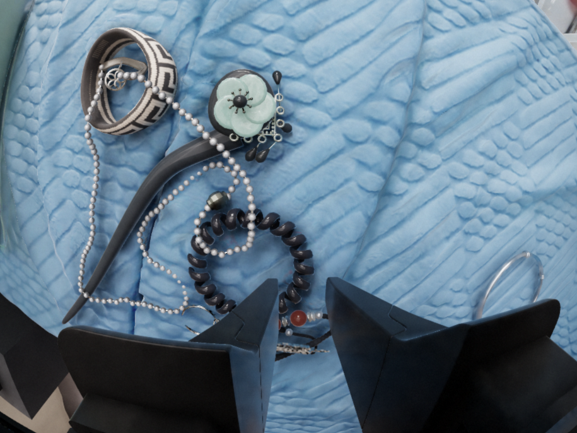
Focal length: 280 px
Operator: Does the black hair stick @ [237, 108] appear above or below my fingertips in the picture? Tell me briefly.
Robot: In the picture, the black hair stick @ [237, 108] is above the fingertips.
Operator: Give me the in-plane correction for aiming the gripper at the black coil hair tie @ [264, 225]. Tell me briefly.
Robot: 1.4 centimeters left and 2.3 centimeters up in the gripper's frame.
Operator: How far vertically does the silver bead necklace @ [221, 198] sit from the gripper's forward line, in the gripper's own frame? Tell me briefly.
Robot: Looks like 3.3 centimeters up.
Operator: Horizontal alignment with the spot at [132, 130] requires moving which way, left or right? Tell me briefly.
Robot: Left!
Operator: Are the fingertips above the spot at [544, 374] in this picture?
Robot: Yes.
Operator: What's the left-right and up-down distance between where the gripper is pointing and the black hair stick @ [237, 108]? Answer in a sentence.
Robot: Adjust 2.4 centimeters left and 6.8 centimeters up.
